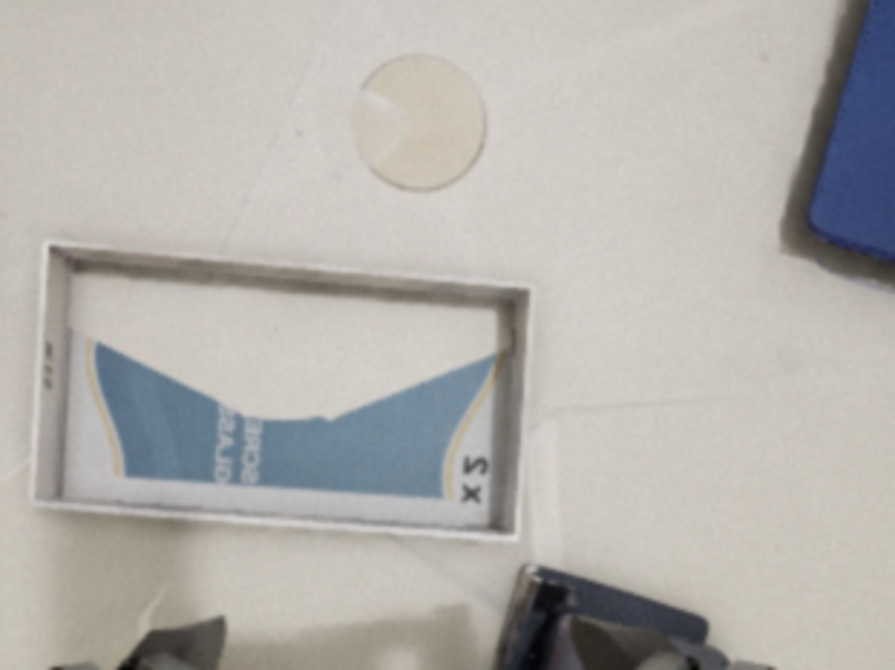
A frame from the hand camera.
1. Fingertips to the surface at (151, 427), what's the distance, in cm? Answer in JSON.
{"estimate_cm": 12.3}
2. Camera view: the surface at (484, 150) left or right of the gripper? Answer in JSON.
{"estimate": "right"}
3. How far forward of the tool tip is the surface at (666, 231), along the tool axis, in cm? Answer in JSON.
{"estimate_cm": 8.5}
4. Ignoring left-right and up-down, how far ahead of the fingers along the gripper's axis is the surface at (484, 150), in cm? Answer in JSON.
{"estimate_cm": 8.6}
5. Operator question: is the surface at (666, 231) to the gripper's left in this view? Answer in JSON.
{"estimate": false}
